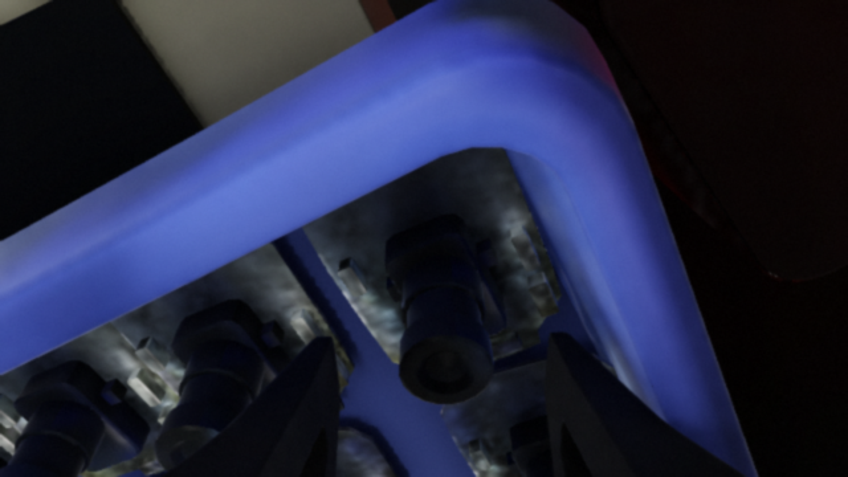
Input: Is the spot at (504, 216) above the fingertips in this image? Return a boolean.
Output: True.
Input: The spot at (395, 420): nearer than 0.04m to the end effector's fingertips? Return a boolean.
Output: False
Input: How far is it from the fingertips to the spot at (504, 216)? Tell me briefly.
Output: Something like 0.034m.
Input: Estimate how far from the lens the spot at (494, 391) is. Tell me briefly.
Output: 0.161m from the camera.
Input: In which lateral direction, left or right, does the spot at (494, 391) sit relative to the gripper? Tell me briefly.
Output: Right, that's it.
